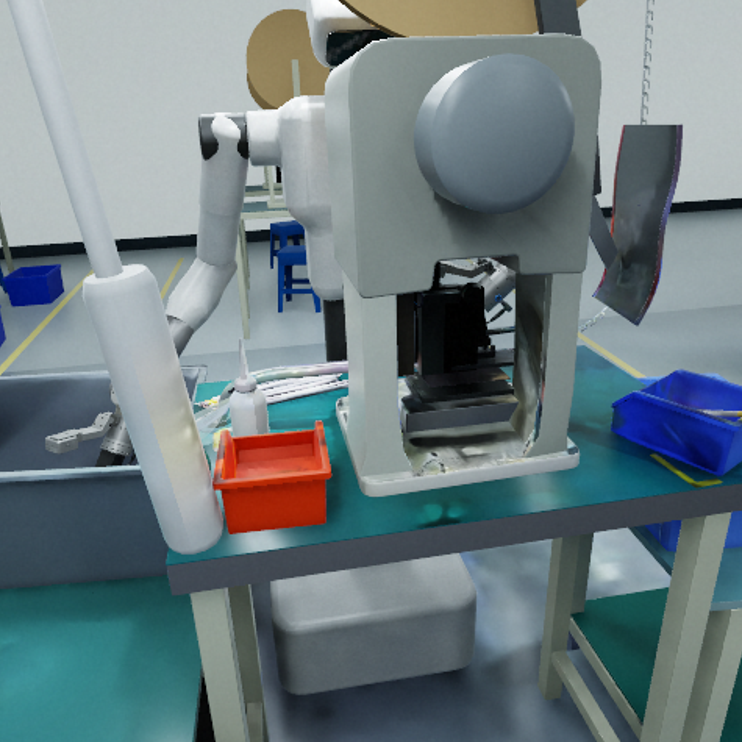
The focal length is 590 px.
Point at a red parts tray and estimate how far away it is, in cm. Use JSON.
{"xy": [253, 485], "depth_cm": 69.0}
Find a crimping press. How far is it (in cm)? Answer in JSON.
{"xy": [411, 131], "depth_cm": 63.9}
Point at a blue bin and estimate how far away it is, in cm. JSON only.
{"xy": [681, 430], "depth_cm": 81.3}
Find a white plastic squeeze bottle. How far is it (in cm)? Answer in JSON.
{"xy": [250, 397], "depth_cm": 89.1}
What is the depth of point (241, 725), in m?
0.797
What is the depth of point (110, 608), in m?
0.964
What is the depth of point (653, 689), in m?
0.950
